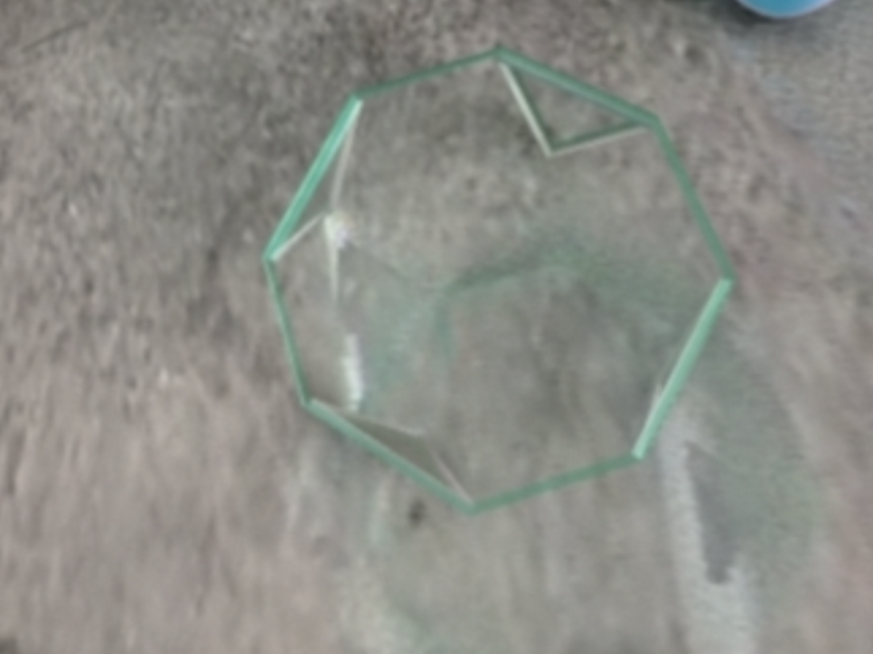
**Estimate the camera's range to the clear octagonal glass stand seen at (473, 207). Give it in centimetres. Answer in a sentence.**
Looking through the camera, the clear octagonal glass stand seen at (473, 207) is about 23.8 centimetres away.

**Before the grasp: does the clear octagonal glass stand seen at (473, 207) fit within a 10 centimetres grip aperture? Write 1 for yes and 0 for no.**
0

